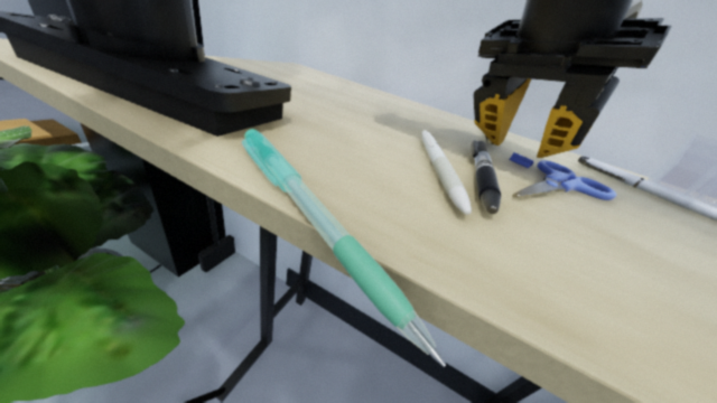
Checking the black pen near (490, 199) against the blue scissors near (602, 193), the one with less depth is the black pen.
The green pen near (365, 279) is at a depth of 6.9 cm.
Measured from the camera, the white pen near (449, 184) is 13.7 cm away.
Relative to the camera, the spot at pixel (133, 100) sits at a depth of 14.8 cm.
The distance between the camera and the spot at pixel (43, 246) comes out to 34.7 cm.
